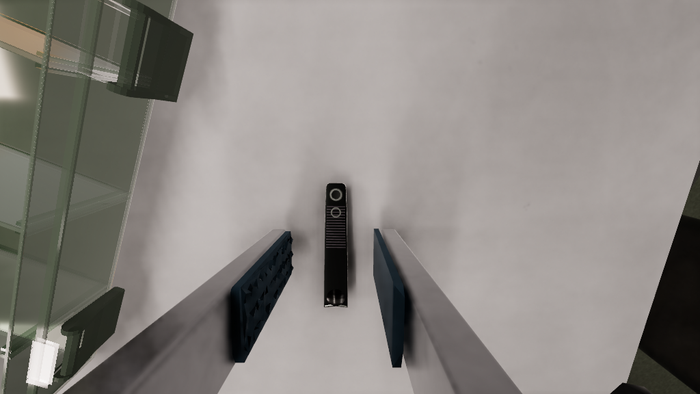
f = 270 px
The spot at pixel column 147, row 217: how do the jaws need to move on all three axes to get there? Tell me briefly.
Shift 8.4 centimeters to the left, 1.2 centimeters up and 1.1 centimeters forward.

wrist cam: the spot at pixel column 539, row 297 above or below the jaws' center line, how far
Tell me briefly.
Go 2.9 centimeters down.

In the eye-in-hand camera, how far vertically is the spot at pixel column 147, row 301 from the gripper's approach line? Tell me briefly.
Moving 3.1 centimeters down aligns it.

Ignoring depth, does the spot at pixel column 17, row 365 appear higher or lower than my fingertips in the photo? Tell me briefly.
The spot at pixel column 17, row 365 is lower in the photo.

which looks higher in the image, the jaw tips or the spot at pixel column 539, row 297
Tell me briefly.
The jaw tips are higher in the image.

